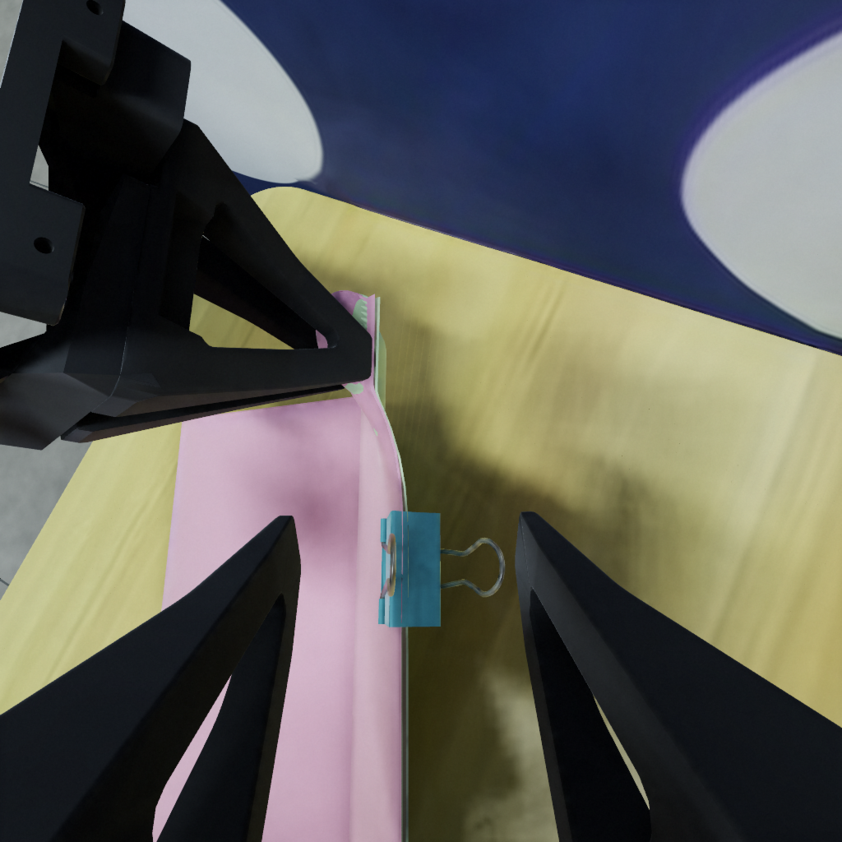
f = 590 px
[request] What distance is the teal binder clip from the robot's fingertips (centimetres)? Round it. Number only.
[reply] 6
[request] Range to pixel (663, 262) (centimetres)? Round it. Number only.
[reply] 26
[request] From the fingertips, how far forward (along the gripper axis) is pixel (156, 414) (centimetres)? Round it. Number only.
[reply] 4
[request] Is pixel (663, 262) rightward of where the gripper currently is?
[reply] Yes.
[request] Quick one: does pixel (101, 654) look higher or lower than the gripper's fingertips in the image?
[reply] Lower.
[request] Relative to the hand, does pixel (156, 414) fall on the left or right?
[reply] left
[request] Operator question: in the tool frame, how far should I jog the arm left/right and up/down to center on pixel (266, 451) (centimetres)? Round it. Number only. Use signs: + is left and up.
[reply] +7, -9
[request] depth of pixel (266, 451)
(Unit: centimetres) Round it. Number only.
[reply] 30
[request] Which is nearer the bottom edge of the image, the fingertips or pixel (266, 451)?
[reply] The fingertips.
